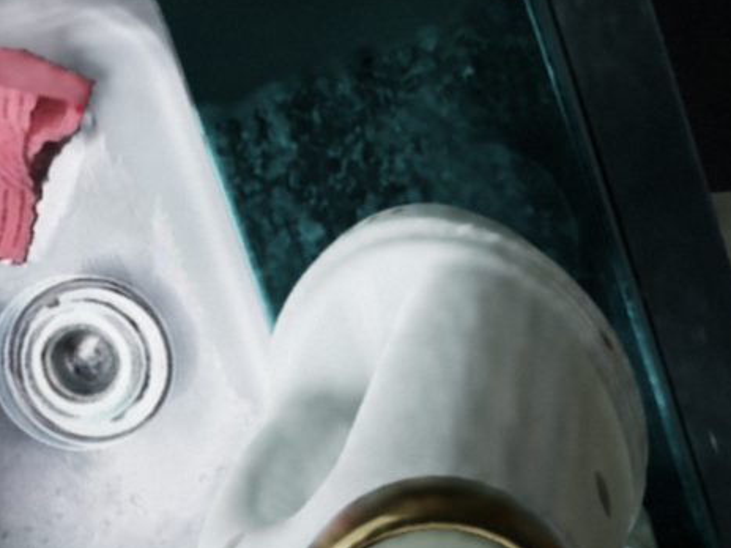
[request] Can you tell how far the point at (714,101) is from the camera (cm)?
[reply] 100.1 cm
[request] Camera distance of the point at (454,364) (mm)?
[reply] 127 mm
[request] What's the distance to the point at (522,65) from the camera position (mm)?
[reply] 375 mm
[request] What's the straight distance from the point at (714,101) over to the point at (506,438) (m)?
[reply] 0.979 m
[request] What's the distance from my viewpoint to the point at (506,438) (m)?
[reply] 0.111 m
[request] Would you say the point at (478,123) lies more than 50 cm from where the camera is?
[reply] no
